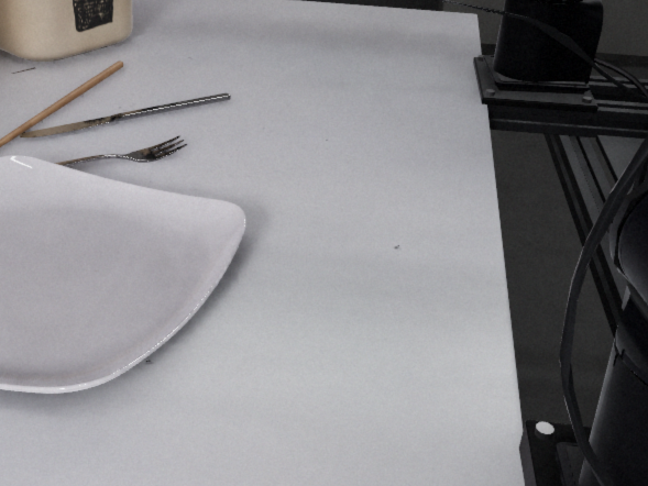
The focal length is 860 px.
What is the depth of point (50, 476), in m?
0.429
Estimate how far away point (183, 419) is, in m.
0.466
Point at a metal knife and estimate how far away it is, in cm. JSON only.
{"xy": [217, 99], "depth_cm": 84.5}
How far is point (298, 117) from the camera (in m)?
0.823
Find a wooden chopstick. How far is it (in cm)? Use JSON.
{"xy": [46, 111], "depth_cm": 80.5}
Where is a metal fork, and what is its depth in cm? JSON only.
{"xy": [140, 155], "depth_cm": 73.9}
